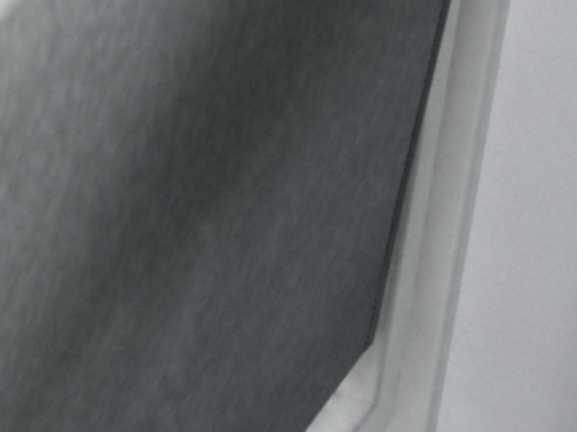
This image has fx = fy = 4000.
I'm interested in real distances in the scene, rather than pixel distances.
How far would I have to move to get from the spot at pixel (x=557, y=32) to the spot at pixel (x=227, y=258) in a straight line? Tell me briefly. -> roughly 297 millimeters
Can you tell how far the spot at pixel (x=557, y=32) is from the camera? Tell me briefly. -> Approximately 1298 millimeters.
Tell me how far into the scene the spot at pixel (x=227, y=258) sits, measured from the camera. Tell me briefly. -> 1029 millimeters from the camera.
